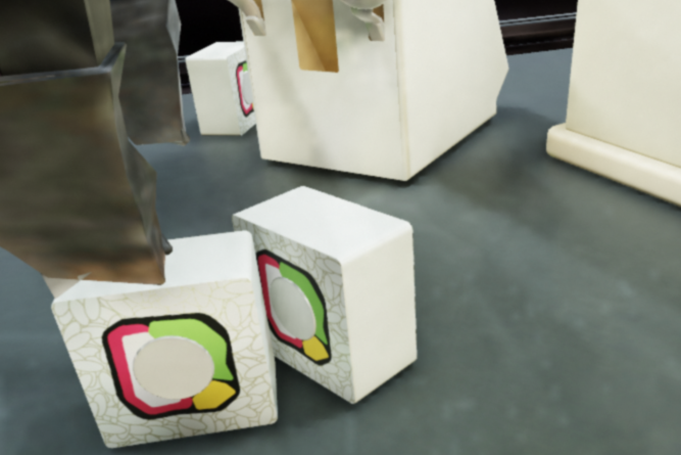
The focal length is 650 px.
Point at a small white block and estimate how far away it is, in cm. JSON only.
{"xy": [205, 376], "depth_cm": 13.3}
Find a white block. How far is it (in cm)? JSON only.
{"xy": [341, 255], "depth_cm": 12.8}
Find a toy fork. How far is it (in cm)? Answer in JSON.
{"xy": [253, 19], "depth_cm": 24.5}
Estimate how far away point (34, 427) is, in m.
0.148
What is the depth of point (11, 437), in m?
0.146
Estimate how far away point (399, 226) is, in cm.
13.7
